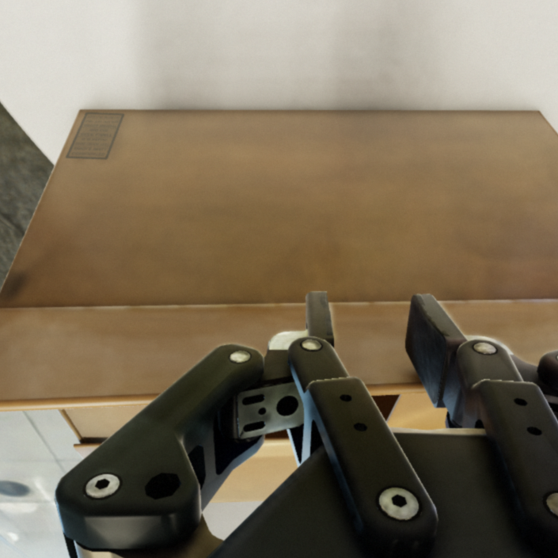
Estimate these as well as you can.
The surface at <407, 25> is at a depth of 454mm.
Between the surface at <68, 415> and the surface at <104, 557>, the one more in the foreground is the surface at <104, 557>.
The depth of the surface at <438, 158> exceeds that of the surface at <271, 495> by 364mm.
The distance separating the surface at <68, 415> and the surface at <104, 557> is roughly 389mm.
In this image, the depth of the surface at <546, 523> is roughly 67mm.
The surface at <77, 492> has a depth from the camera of 75mm.
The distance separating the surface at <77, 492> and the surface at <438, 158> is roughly 432mm.
